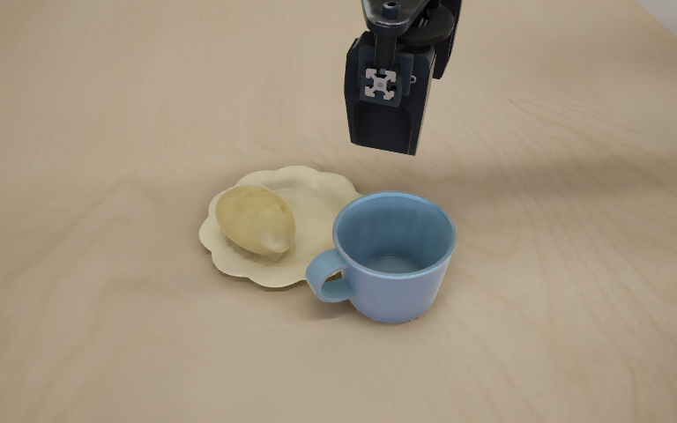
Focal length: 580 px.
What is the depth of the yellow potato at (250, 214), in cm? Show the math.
True size ≈ 4.6 cm
Endpoints: (219, 197), (294, 239)
Size in the image = sqrt((294 - 219)^2 + (239 - 197)^2) = 86 px
Distance = focal length * true size / size in the image = 580 * 4.6 / 86 = 31.0 cm
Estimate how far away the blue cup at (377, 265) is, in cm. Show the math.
True size ≈ 6.3 cm
Endpoints: (360, 311), (406, 192)
Size in the image = sqrt((406 - 360)^2 + (311 - 192)^2) = 128 px
Distance = focal length * true size / size in the image = 580 * 6.3 / 128 = 28.5 cm
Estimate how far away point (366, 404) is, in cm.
25.0
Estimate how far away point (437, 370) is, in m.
0.26
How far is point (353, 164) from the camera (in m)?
0.38
